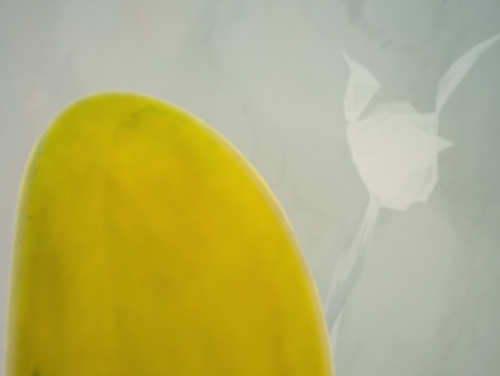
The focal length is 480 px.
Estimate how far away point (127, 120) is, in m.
0.060
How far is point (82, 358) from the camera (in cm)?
5.9
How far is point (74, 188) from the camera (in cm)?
5.9
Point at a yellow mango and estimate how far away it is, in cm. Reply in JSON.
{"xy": [218, 367], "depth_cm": 5.8}
